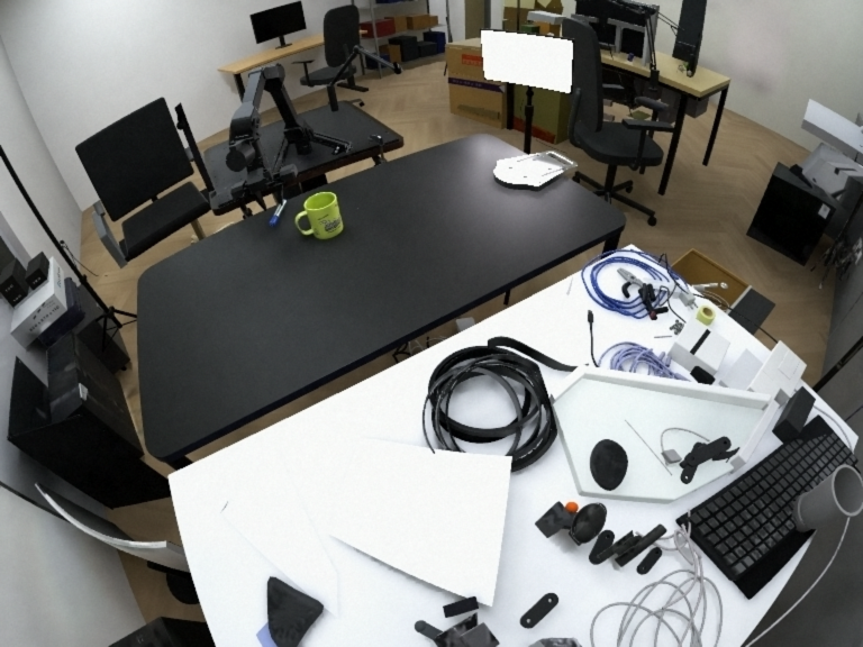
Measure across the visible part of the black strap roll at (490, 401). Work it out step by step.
Actual span ~ 23.0 cm
Edge pixels: (429, 382), (554, 421)
Apparent span = sqrt((554 - 429)**2 + (421 - 382)**2) = 131 px
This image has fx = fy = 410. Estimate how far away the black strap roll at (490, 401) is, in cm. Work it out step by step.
Distance from the camera = focal length * actual span / apparent span = 410 * 23.0 / 131 = 72.0 cm
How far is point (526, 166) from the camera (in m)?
1.178
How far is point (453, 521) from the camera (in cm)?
54.9
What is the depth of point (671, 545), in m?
0.512
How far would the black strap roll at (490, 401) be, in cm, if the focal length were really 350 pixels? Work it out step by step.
Distance from the camera = focal length * actual span / apparent span = 350 * 23.0 / 131 = 61.5 cm
